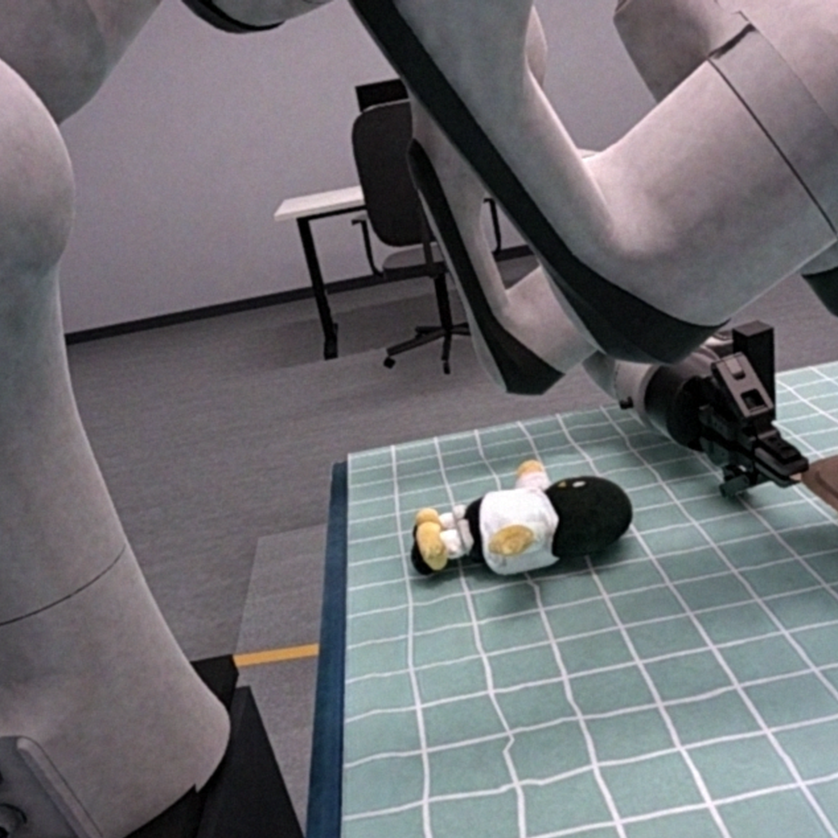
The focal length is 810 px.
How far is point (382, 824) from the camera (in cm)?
43.2
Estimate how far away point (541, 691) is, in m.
0.51
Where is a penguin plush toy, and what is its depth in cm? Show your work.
Pixel: (525, 516)
Edges: (412, 545), (625, 491)
Size in the image = √((625 - 412)² + (545 - 491)²) = 220 px
True size ≈ 17.0 cm
Depth = focal length × true size / size in the image = 810 × 17.0 / 220 = 62.6 cm
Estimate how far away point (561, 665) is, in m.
0.53
